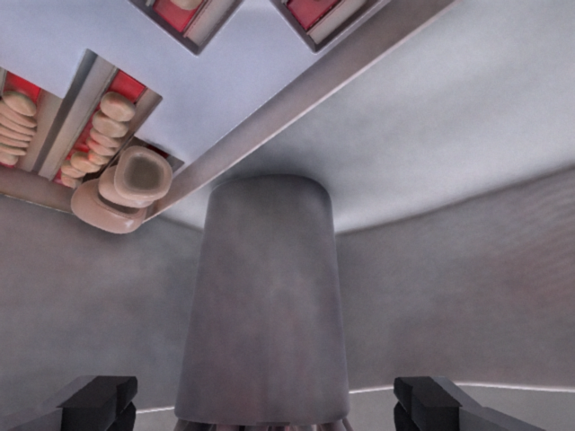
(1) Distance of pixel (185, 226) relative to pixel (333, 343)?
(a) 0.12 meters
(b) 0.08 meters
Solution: (a) 0.12 meters
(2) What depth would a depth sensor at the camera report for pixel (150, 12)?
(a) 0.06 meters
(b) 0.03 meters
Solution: (a) 0.06 meters
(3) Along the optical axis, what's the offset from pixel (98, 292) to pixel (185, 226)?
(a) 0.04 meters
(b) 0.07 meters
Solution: (a) 0.04 meters
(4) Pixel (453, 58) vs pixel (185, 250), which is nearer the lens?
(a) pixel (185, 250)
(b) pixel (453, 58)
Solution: (b) pixel (453, 58)
